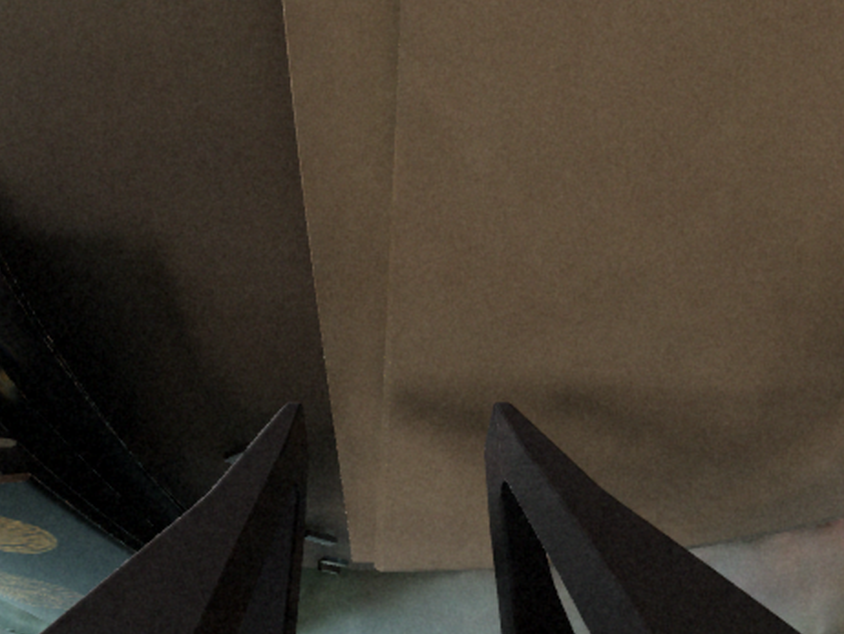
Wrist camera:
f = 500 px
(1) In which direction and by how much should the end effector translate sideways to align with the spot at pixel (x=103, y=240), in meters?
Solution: left: 0.086 m
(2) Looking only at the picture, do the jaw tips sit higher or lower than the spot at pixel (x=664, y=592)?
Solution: higher
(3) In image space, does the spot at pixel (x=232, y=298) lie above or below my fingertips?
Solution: above
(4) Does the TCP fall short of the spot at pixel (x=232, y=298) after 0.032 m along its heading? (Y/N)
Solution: Y
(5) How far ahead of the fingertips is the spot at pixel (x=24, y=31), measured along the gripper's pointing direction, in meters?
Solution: about 0.040 m
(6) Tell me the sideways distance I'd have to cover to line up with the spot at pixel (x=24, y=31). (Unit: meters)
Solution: left: 0.085 m
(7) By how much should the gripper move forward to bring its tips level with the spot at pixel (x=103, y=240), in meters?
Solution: about 0.058 m
